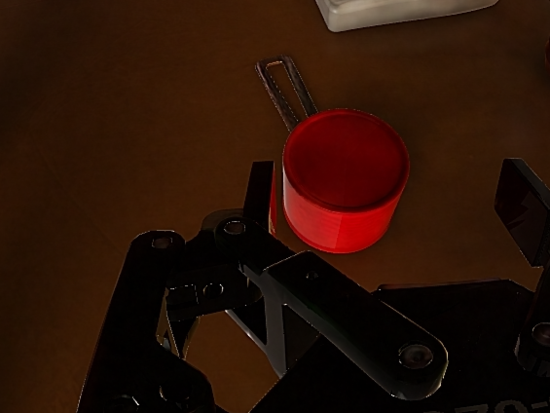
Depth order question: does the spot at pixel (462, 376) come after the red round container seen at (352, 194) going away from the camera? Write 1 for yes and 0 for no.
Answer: 0
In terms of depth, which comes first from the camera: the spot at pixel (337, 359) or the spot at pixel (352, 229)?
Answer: The spot at pixel (337, 359).
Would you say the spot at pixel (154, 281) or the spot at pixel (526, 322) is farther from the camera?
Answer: The spot at pixel (154, 281).
